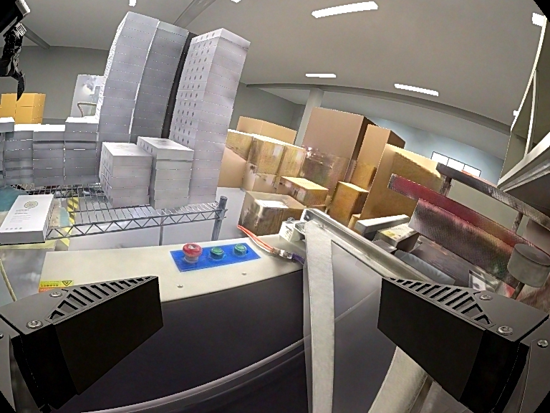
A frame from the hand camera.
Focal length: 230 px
If you measured straight from the white box at x=46, y=133 to the surface at x=488, y=245 with a ruler, what would you get?
Answer: 125.7 cm.
Which one is closer up, the white box at x=46, y=133 or the surface at x=171, y=125?
Answer: The white box at x=46, y=133.
From where the camera stands, is the surface at x=200, y=270 or the surface at x=450, y=247 closer?
Answer: The surface at x=200, y=270.
